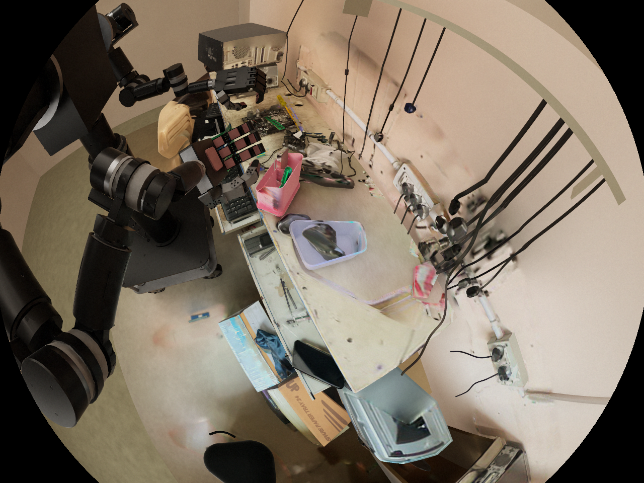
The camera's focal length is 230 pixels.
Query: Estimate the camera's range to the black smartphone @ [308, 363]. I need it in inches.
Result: 23.3
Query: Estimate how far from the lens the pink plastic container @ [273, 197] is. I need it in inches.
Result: 24.3
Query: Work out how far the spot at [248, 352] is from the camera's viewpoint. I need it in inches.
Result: 38.3
